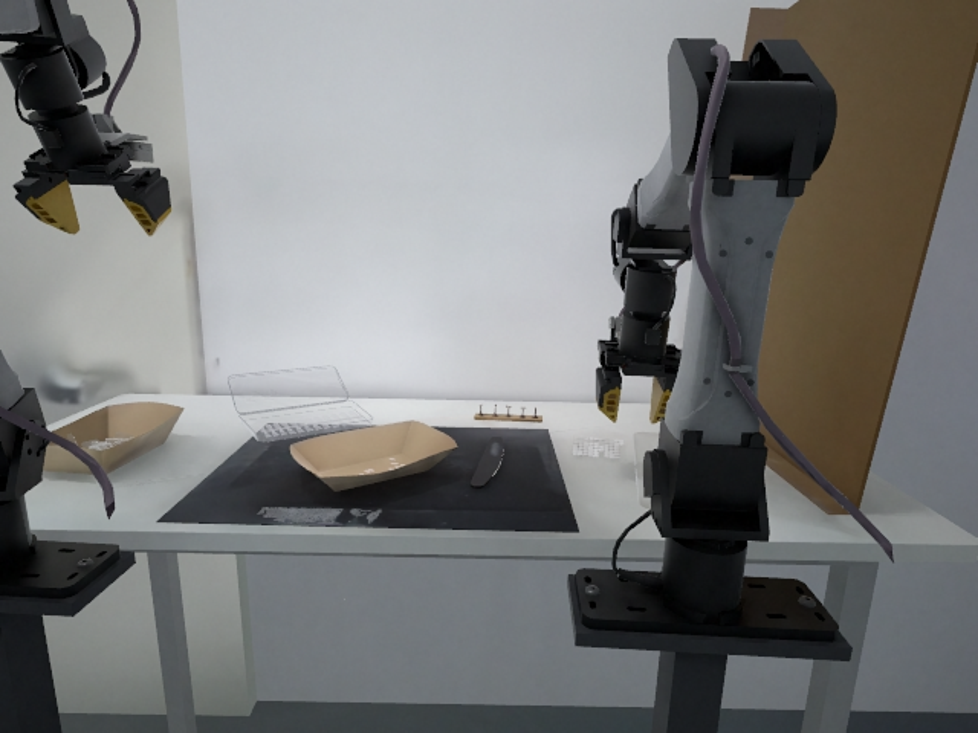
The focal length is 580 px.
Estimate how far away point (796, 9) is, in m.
0.927
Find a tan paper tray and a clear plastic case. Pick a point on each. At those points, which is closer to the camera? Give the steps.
Tan paper tray: pixel (330, 452), depth ≈ 76.8 cm
Clear plastic case: pixel (318, 400), depth ≈ 101.8 cm
Depths: 76.8 < 101.8
Closer to the camera: tan paper tray
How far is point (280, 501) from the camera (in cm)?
67.5
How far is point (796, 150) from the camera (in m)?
0.386
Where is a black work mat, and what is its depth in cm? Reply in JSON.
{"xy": [543, 495], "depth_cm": 70.7}
